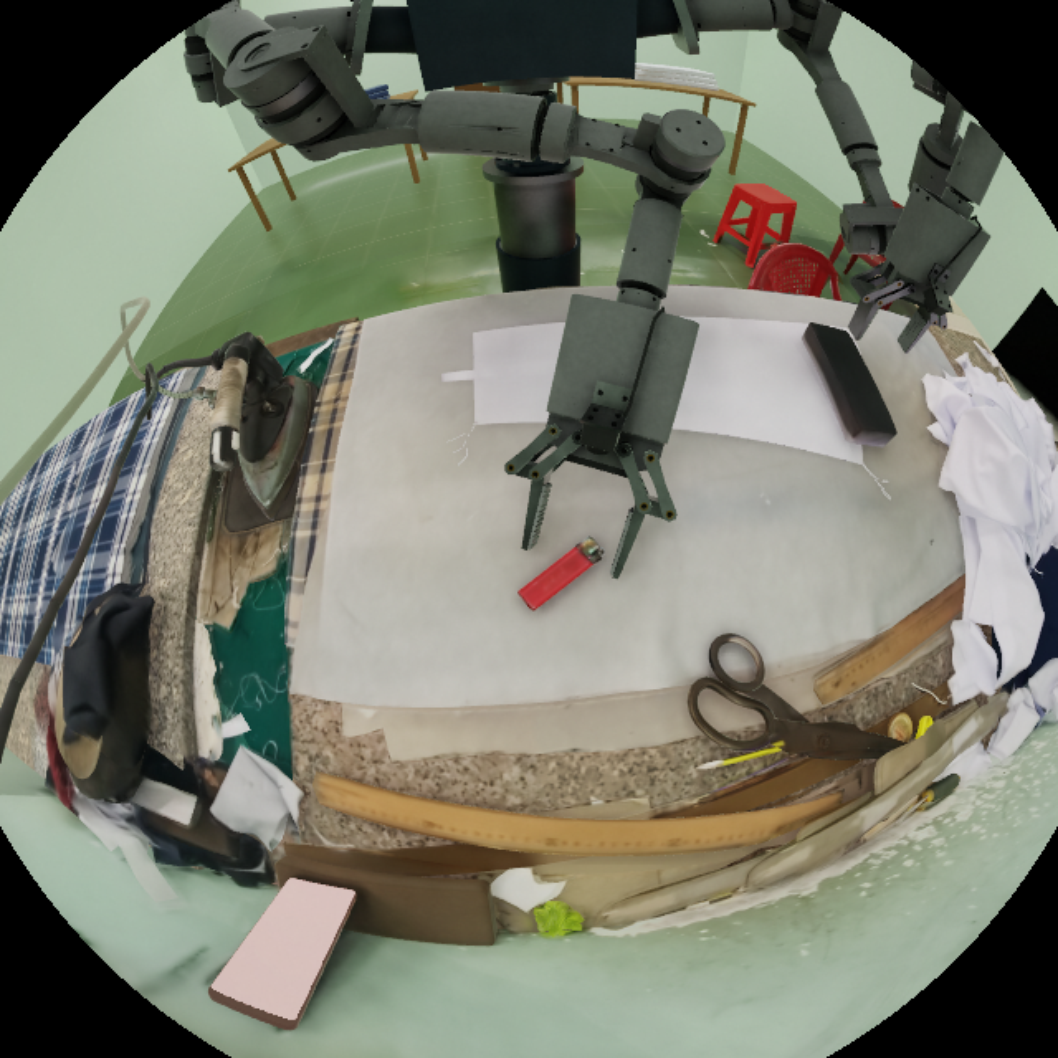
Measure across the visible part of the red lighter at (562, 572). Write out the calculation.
True size ≈ 8.1 cm
Opposite edges: (524, 603), (598, 545)
Size in the image = √((598 - 524)² + (603 - 545)²) = 94 px
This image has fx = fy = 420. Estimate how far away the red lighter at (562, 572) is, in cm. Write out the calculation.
Distance from the camera = focal length · true size / size in the image = 420 · 8.1 / 94 = 36.2 cm
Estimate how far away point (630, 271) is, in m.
0.262
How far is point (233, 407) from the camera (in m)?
0.369
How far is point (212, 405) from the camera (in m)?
0.410
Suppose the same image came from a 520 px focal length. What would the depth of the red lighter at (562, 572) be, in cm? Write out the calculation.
Distance from the camera = focal length · true size / size in the image = 520 · 8.1 / 94 = 44.8 cm
